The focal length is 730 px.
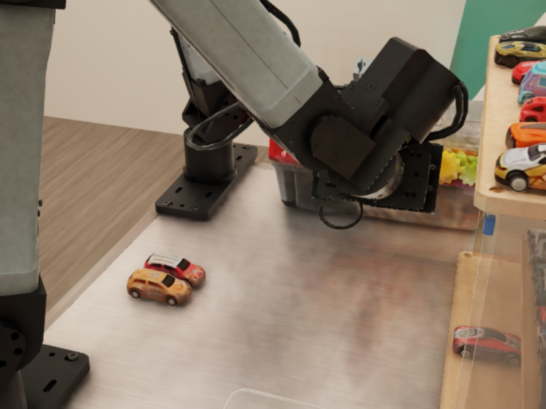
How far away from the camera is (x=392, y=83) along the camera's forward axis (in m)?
0.563

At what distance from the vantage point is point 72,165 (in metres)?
2.551

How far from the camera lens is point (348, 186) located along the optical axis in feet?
1.932

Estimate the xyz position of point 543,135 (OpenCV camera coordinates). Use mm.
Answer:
(160, -41, 430)

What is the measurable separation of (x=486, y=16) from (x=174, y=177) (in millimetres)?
1140

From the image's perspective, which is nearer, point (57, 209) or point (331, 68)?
point (57, 209)

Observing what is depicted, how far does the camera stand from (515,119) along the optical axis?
498mm

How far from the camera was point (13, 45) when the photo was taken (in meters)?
0.419

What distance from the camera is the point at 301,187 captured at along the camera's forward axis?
0.867 meters

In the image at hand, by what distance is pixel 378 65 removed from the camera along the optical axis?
581mm

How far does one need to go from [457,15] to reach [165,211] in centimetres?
167.7

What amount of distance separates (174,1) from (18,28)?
9.6 cm

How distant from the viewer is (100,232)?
85.06 inches

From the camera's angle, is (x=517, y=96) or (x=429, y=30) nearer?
(x=517, y=96)

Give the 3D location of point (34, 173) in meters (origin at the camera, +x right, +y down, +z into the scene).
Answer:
(-0.153, -0.020, 0.466)

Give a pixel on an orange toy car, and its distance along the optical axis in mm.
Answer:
[158, 282], 719 mm

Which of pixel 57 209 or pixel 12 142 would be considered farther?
pixel 57 209

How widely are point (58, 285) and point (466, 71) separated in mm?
1225
